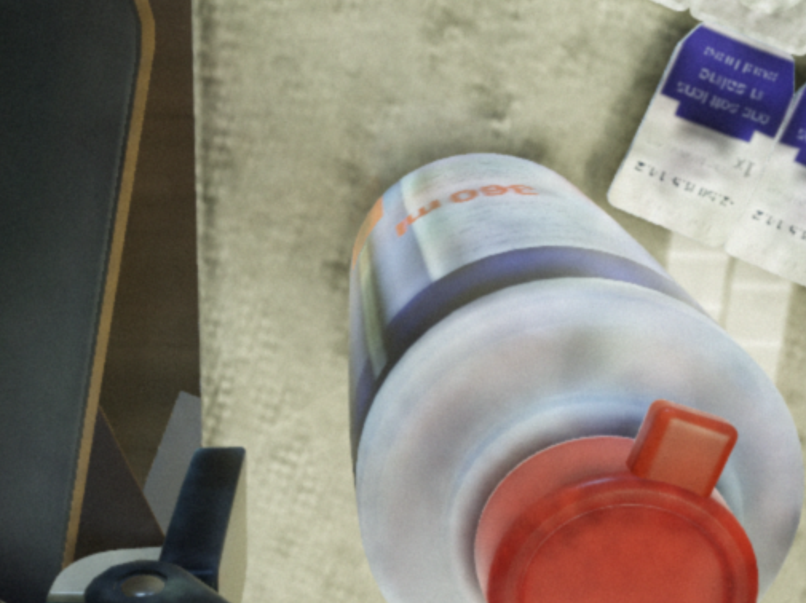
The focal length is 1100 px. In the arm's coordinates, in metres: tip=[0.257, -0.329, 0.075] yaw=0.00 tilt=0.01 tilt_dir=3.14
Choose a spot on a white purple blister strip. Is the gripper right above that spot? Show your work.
White purple blister strip: pixel (754, 142)
Where the gripper would land: (460, 294)
Gap right in the picture ~ 0.062 m
Gap up in the picture ~ 0.040 m
Picture right, in the arm's axes = (cos(yaw), sin(yaw)) = (cos(0.00), sin(0.00)) = (1.000, 0.000)
Picture up, in the arm's axes = (-sin(yaw), cos(yaw)) = (0.000, 1.000)
Move = gap right * picture right + gap up * picture up = 0.062 * (1.000, 0.000) + 0.040 * (0.000, 1.000) = (0.062, 0.040) m
Goal = tip + move = (0.257, -0.329) + (0.062, 0.040) = (0.319, -0.289) m
Distance to move = sqrt(0.062**2 + 0.040**2) = 0.074 m
Lined up (within 0.02 m)? 0.074 >= 0.02, so no
